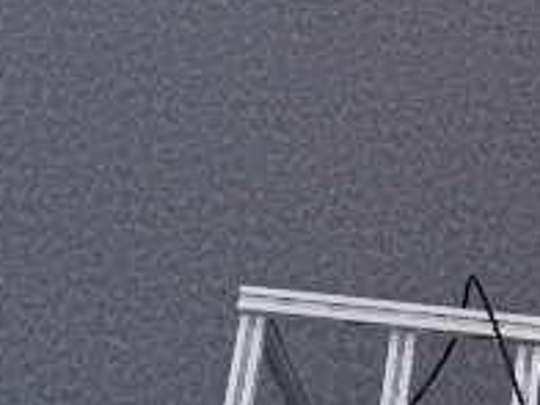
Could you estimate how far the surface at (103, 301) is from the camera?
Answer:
6.0 ft
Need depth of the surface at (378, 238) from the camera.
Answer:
5.9 ft
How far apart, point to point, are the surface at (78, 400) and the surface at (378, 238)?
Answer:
1.4 ft
